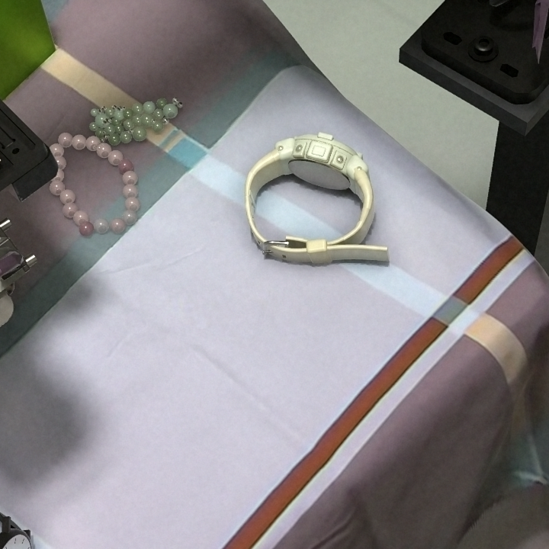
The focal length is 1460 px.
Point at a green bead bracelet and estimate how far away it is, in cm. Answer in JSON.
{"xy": [139, 133], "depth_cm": 76.0}
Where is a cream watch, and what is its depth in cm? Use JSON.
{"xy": [336, 169], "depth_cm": 70.9}
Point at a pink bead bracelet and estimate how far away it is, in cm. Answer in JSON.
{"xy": [59, 152], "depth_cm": 76.4}
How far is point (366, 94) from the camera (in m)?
1.296
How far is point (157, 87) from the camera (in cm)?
78.3
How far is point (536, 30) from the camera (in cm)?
68.8
